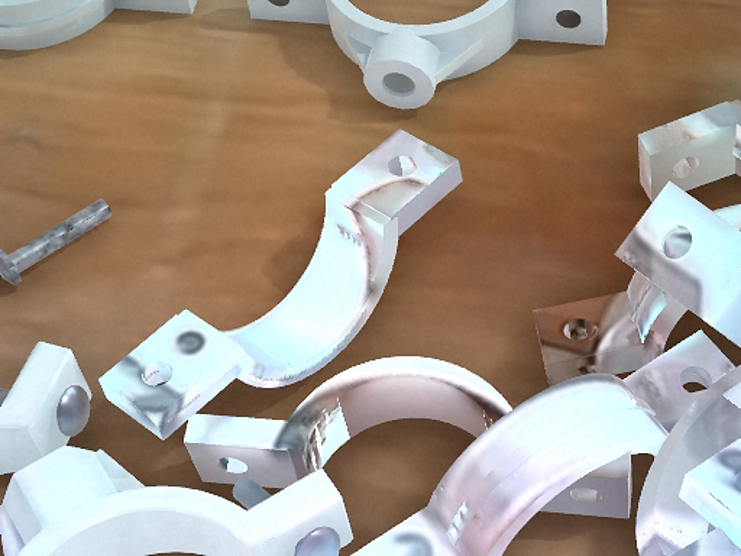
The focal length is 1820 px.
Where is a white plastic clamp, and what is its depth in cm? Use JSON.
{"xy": [446, 47], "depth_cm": 40.9}
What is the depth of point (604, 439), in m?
0.333
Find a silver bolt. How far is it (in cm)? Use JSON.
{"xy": [16, 259], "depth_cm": 39.6}
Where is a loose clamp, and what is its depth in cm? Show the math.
Position in the image: (430, 388)
Endpoints: (192, 460), (487, 382)
Size in the image = sqrt((487 - 192)**2 + (460 - 382)**2) = 305 px
Real size ~ 6.0 cm
Depth = focal length * real size / size in the image = 1820 * 6.0 / 305 = 35.8 cm
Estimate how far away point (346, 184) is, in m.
0.377
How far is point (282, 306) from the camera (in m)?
0.381
